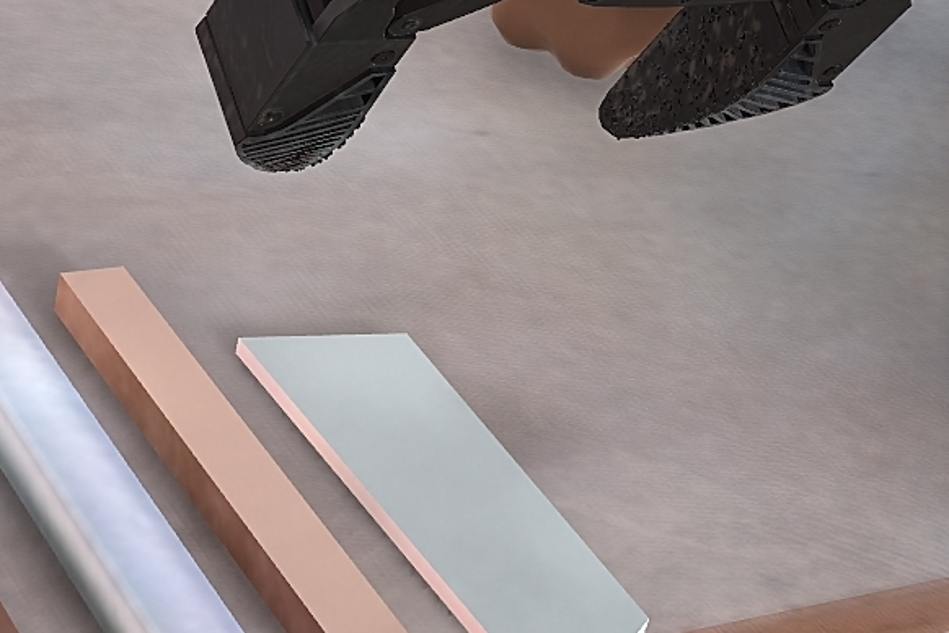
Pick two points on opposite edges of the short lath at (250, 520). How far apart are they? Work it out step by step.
Actual span ≈ 2.3 cm
Endpoints: (222, 543), (295, 486)
Span in the image = sqrt((295 - 222)^2 + (543 - 486)^2) = 93 px
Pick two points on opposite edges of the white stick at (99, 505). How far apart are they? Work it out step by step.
Actual span ≈ 2.6 cm
Endpoints: (45, 540), (138, 481)
Span in the image = sqrt((138 - 45)^2 + (540 - 481)^2) = 110 px
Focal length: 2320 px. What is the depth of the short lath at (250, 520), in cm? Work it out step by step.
Distance from the camera = focal length * actual span / span in the image = 2320 * 2.3 / 93 = 57.4 cm
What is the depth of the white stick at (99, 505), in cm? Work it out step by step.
Distance from the camera = focal length * actual span / span in the image = 2320 * 2.6 / 110 = 54.8 cm
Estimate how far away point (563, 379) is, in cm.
65.6
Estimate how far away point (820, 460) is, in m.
0.648
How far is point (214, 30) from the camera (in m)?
0.460
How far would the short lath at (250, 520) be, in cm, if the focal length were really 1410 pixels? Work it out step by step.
Distance from the camera = focal length * actual span / span in the image = 1410 * 2.3 / 93 = 34.9 cm
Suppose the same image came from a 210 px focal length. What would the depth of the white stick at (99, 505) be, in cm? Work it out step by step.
Distance from the camera = focal length * actual span / span in the image = 210 * 2.6 / 110 = 5.0 cm
